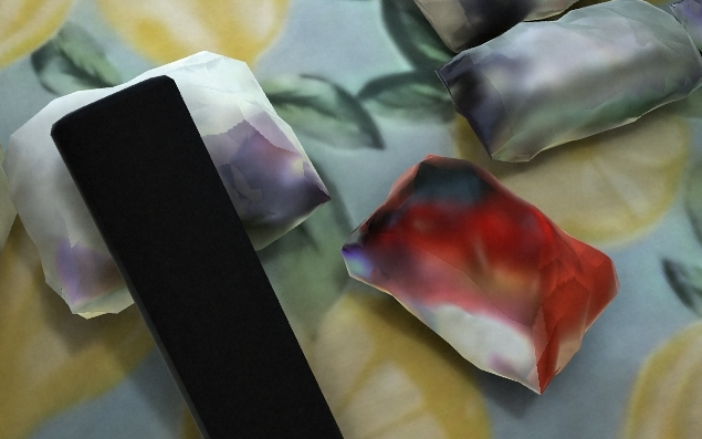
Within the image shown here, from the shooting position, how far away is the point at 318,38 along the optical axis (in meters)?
0.305

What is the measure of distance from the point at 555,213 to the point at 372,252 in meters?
0.068

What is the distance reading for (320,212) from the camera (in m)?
0.268

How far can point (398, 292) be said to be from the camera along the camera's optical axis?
0.782 feet

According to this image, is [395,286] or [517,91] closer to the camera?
[395,286]

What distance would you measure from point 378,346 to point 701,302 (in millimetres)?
91

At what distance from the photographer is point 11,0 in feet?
1.005

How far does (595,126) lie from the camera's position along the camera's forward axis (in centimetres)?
28.4

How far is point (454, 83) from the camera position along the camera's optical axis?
279 mm

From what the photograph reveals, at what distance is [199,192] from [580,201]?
0.416ft

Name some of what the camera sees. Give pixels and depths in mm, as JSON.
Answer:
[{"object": "red sweet packet", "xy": [494, 315], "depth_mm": 223}, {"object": "snack packet", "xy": [575, 64], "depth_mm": 271}]

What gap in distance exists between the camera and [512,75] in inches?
10.55

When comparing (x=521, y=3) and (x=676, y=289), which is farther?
(x=521, y=3)

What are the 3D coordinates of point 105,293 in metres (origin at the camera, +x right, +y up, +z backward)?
(-0.056, -0.017, -0.221)

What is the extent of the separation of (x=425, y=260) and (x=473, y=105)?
0.064 metres

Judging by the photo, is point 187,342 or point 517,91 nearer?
point 187,342

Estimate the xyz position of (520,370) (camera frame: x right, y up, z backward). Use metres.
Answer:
(0.039, -0.035, -0.224)

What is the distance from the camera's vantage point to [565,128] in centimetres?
27.3
